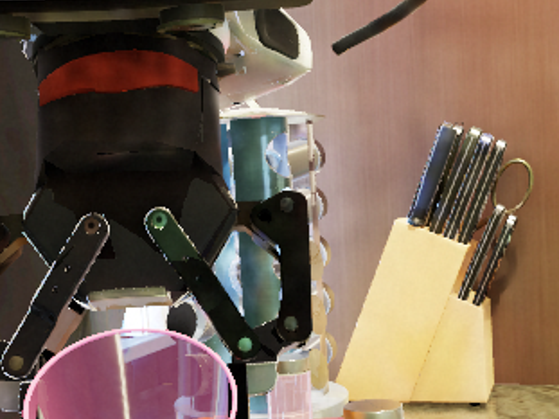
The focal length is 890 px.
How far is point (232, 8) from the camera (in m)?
0.305
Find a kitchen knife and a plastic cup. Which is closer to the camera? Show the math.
Kitchen knife: pixel (450, 202), depth ≈ 100.5 cm
Plastic cup: pixel (126, 398), depth ≈ 37.0 cm
Depths: 37.0 < 100.5
Closer: plastic cup
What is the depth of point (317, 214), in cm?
99.2
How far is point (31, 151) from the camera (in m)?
0.894
